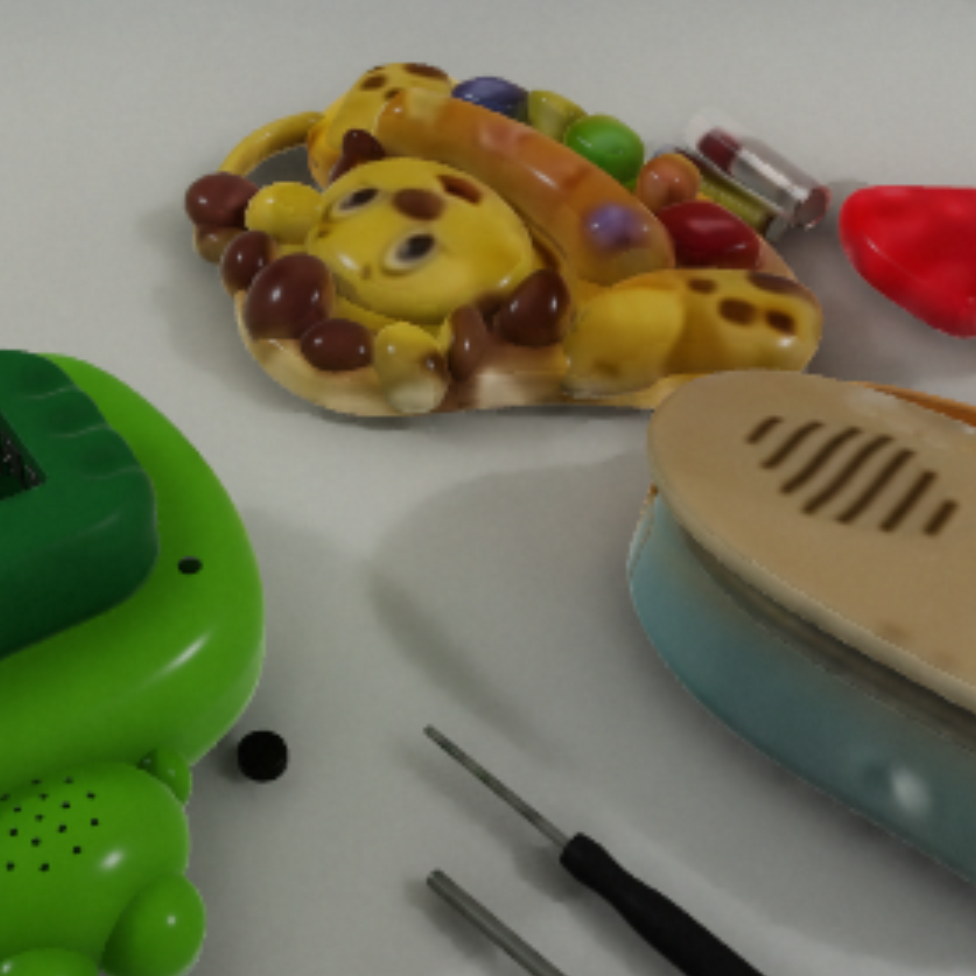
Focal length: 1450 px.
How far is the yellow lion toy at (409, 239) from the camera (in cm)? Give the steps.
Actual span ≈ 14.2 cm
Endpoints: (192, 246), (751, 229)
Span in the image = √((751 - 192)² + (246 - 229)²) = 559 px
Depth = focal length × actual span / span in the image = 1450 × 14.2 / 559 = 36.8 cm
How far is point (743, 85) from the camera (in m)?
0.469
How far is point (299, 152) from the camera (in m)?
0.431
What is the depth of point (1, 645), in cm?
22.8
